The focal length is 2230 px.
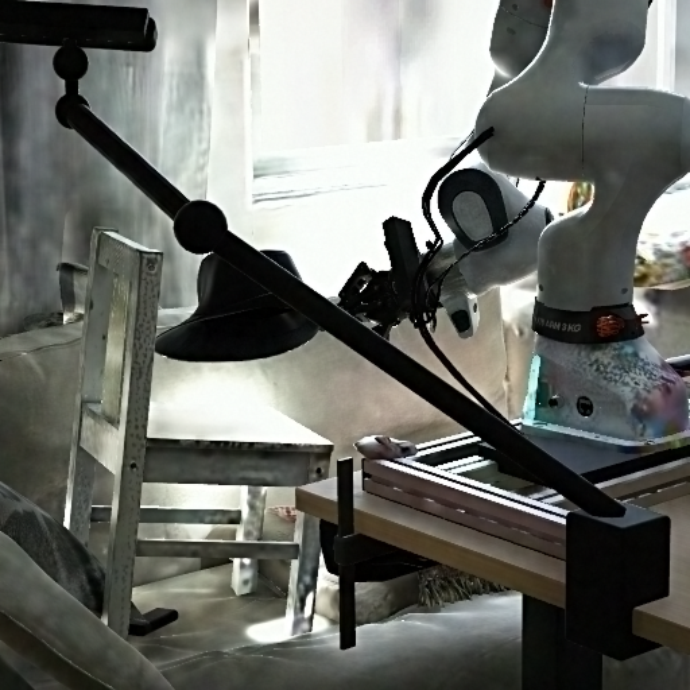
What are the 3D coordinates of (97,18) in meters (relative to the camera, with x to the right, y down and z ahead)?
(-0.253, -0.335, 2.283)

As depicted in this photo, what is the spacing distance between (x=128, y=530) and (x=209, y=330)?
386mm

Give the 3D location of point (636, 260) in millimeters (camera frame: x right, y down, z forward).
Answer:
(463, -134, 3541)

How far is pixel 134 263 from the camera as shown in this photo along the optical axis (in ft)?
9.426

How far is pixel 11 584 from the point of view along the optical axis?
2597mm

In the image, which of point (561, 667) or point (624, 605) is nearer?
point (624, 605)

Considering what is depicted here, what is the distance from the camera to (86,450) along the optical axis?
3.042 meters

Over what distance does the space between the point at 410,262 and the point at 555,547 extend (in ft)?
2.417

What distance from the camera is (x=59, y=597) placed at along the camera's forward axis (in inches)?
104.84

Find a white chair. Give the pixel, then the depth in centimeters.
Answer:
(252, 460), 293.2 centimeters

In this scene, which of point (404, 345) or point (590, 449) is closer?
point (590, 449)

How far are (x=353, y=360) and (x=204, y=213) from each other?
134.4cm

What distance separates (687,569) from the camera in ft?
7.378

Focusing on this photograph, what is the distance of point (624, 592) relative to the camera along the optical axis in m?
2.134

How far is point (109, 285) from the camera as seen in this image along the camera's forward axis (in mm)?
3057

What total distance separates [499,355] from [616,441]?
1.116 meters

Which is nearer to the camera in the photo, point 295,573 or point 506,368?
point 295,573

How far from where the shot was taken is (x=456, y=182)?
2.908 metres
